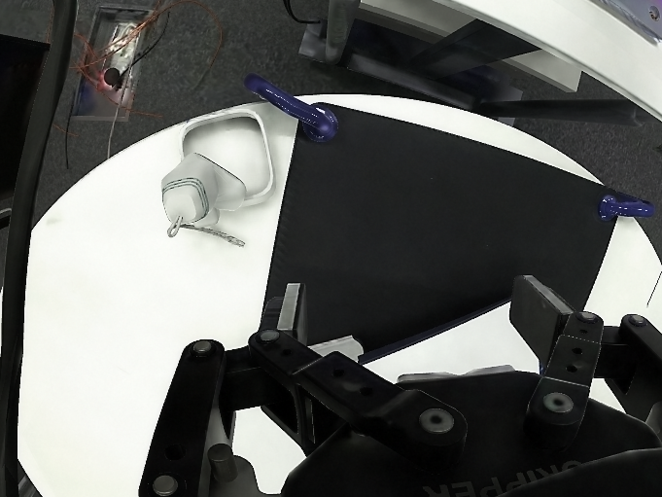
### What depth would a depth sensor at the camera report for the spot at pixel (514, 402)?
8.1 cm

### So how far away from us is the spot at pixel (617, 411) in this picture?
7.1 cm

### Which is further off, the blue clamp at (321, 116) or the spot at pixel (384, 299)?
the spot at pixel (384, 299)

### Which one's nearer, the spot at pixel (280, 169) or the spot at pixel (577, 392)?
the spot at pixel (577, 392)

